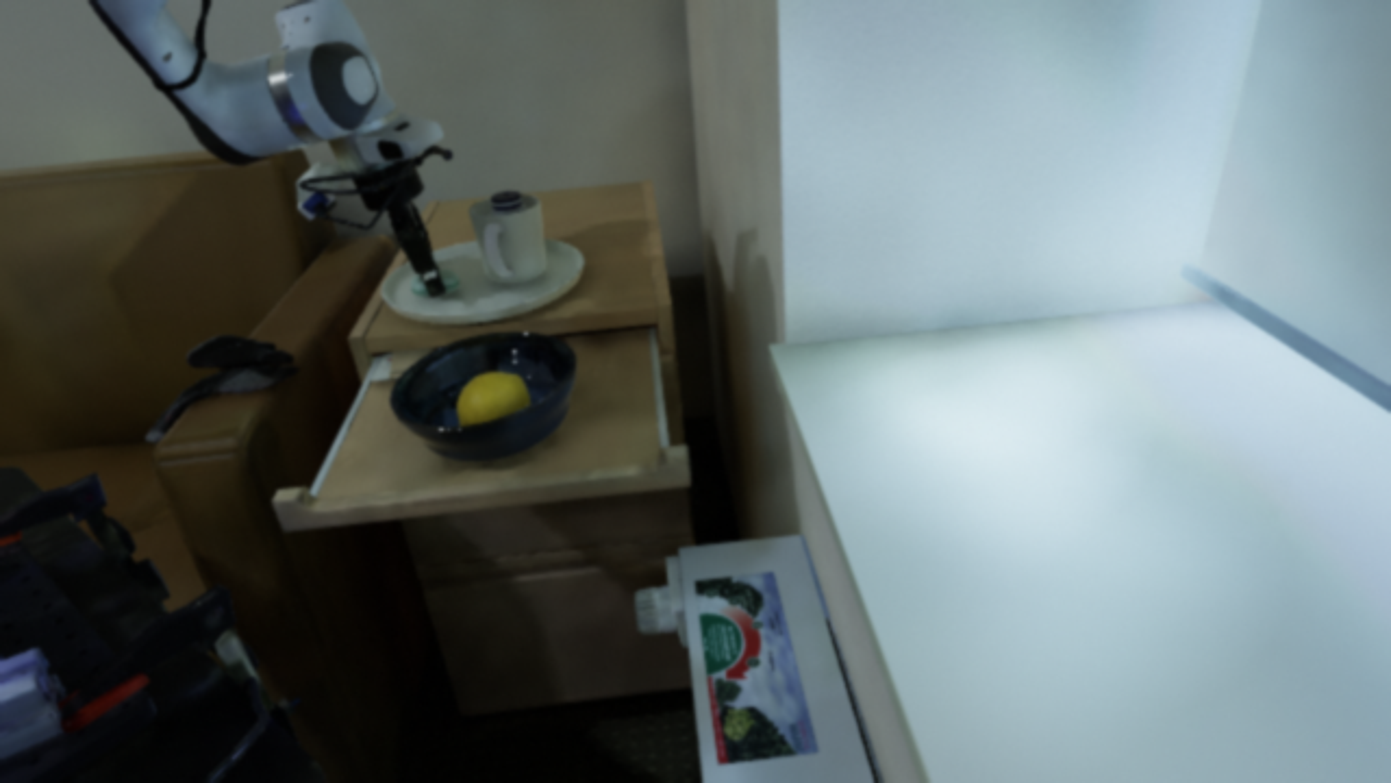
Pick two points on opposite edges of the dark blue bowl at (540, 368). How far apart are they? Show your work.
Physical size ≈ 17.0 cm
Edges: (400, 419), (575, 375)
Size in pixels = √((575 − 400)² + (419 − 375)²) = 180 px
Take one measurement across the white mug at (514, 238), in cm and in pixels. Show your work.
Physical size ≈ 8.2 cm
Edges: (478, 242), (543, 236)
Size in pixels = √((543 − 478)² + (242 − 236)²) = 65 px
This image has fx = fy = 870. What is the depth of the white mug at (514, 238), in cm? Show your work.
Distance = focal length × physical size / size in pixels = 870 × 8.2 / 65 = 109.8 cm
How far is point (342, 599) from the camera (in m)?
1.15
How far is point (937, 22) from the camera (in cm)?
72.1
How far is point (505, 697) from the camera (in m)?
1.34
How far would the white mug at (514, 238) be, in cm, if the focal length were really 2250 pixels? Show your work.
Distance = focal length × physical size / size in pixels = 2250 × 8.2 / 65 = 283.8 cm
